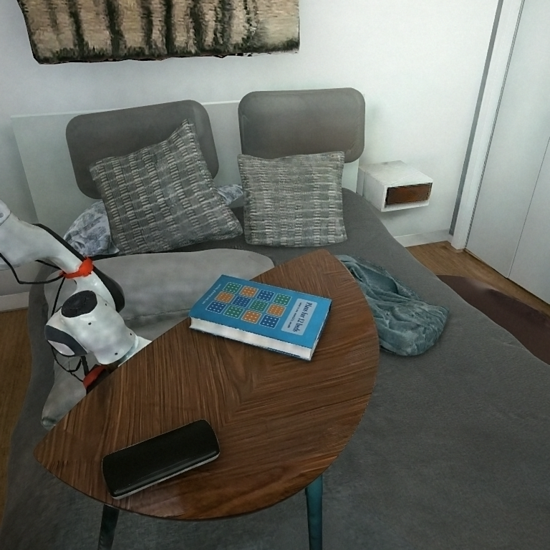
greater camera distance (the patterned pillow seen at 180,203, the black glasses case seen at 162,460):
The patterned pillow.
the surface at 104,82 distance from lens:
2.24 m.
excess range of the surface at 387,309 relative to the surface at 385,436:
0.36 m.
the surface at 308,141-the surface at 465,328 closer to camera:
The surface at 465,328.
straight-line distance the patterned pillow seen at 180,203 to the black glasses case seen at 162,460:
1.46 m.
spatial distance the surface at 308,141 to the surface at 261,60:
0.46 m.
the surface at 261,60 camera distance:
2.40 m.
